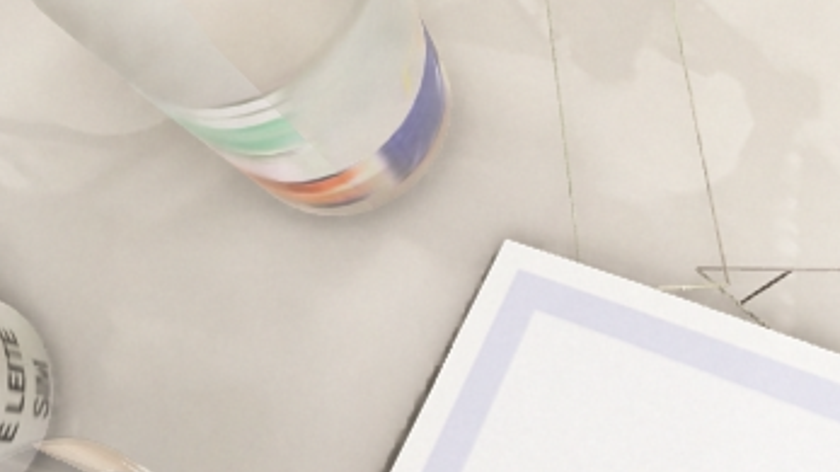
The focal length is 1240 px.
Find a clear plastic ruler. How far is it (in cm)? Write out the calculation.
Location: (647, 173)
Edges: (561, 129), (696, 112)
Apparent size = sqrt((696 - 561)^2 + (129 - 112)^2) = 136 px
Real size: about 4.9 cm
Depth = focal length * real size / apparent size = 1240 * 4.9 / 136 = 44.7 cm
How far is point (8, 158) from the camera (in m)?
0.466
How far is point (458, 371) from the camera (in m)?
0.407
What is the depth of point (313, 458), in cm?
42.8
